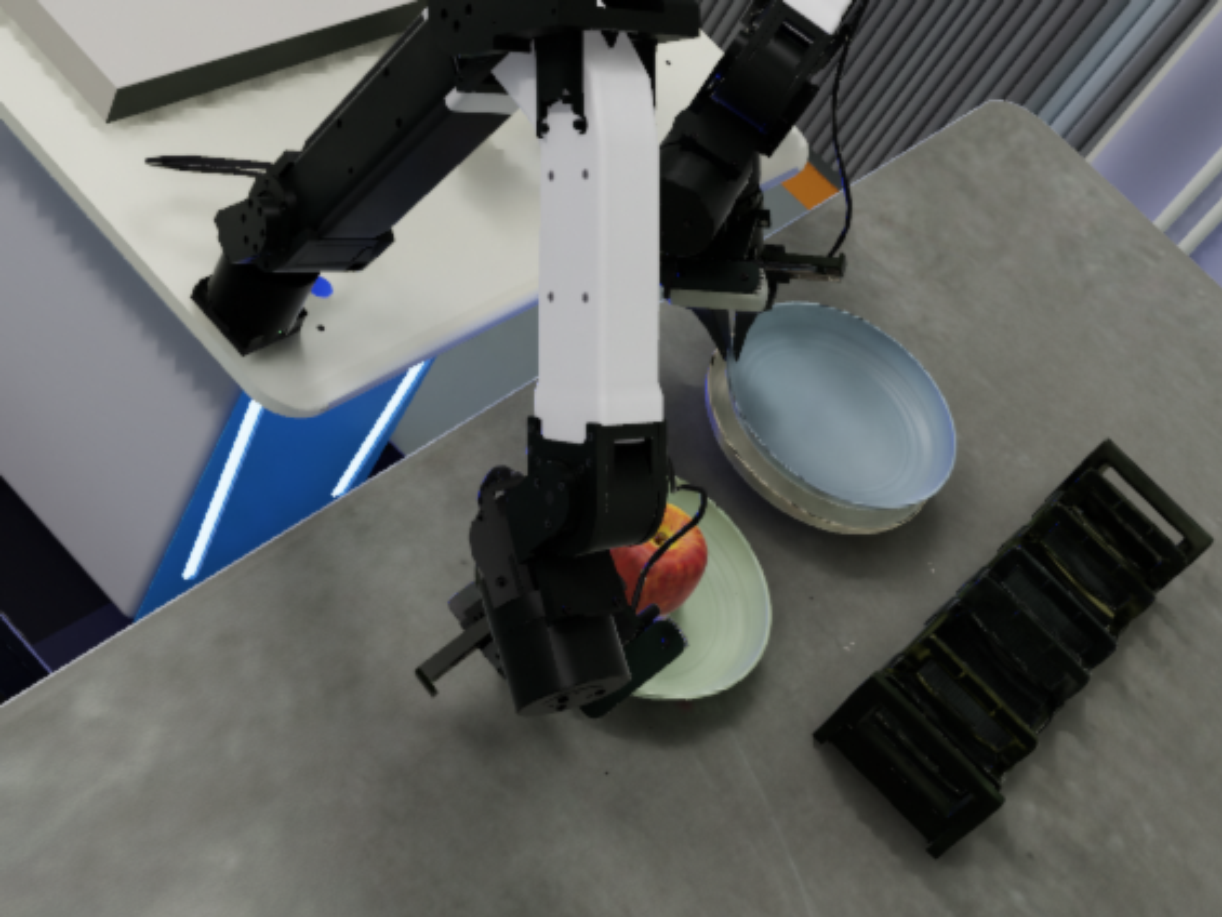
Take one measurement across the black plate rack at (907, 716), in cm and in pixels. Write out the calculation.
True size ≈ 12.1 cm
Opposite edges: (960, 586), (1071, 696)
Size in the image = √((1071 − 960)² + (696 − 586)²) = 156 px
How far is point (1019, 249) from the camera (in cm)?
173.7
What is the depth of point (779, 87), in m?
1.179
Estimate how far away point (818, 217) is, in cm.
161.5
